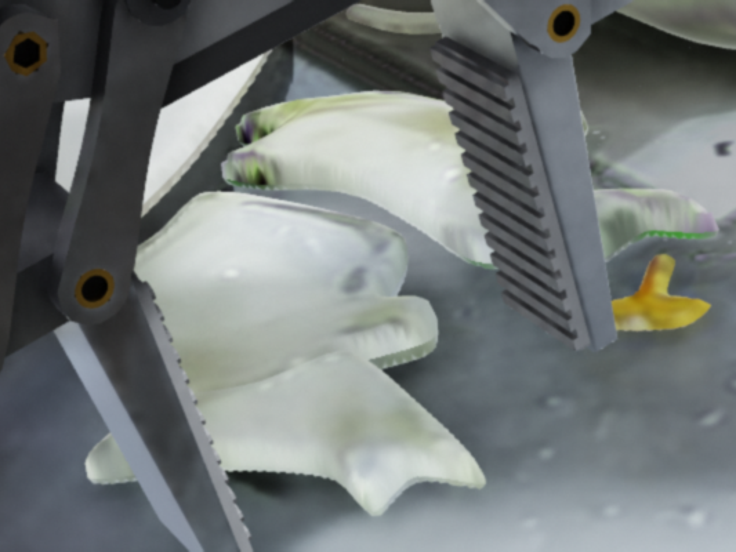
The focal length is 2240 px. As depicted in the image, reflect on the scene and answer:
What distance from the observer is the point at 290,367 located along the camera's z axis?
1.316 feet

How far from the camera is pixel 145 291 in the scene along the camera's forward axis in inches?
12.74

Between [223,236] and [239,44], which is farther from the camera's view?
[223,236]

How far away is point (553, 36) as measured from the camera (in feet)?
1.11

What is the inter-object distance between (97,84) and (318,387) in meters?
0.10

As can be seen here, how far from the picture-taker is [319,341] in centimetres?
40.4

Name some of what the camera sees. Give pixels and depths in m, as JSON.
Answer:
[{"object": "yellow-orange scrap", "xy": [657, 305], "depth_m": 0.399}]

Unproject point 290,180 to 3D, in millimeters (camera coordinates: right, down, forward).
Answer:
(-16, -20, 459)

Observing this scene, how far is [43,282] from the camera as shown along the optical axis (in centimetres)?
31.3

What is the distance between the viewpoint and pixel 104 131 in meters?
0.30

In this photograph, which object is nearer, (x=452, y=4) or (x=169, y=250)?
(x=452, y=4)

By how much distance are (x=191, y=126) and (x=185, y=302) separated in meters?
0.04

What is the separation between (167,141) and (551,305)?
4.09 inches

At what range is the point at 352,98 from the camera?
462 mm

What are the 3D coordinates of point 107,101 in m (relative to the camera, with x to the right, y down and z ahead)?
(-0.035, -0.024, 0.302)

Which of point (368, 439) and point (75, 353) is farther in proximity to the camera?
point (368, 439)

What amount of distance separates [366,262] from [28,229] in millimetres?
110

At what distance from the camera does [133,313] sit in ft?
1.06
